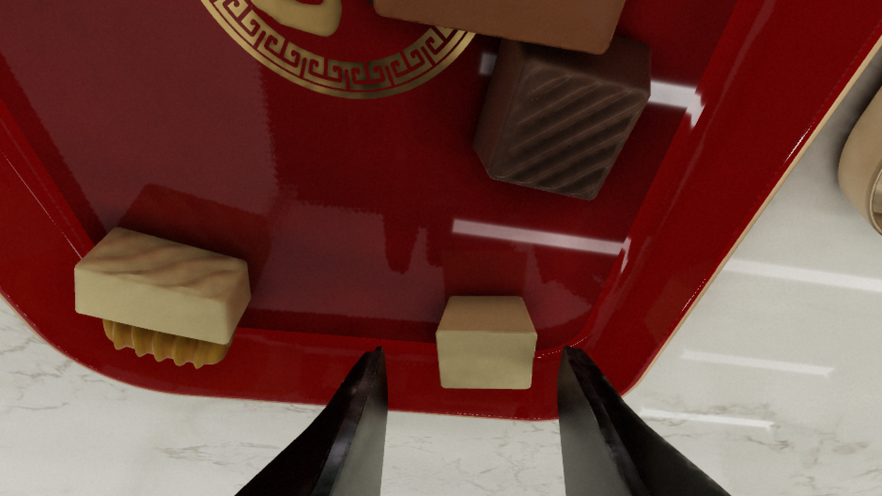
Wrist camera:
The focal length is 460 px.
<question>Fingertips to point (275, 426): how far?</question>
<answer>0.119m from the fingertips.</answer>
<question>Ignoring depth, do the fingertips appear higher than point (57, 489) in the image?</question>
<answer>Yes.</answer>
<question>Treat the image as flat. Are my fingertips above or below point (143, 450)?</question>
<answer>The fingertips appear above point (143, 450) in the image.</answer>
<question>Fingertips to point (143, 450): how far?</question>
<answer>0.195m from the fingertips.</answer>
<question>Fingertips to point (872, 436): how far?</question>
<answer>0.188m from the fingertips.</answer>
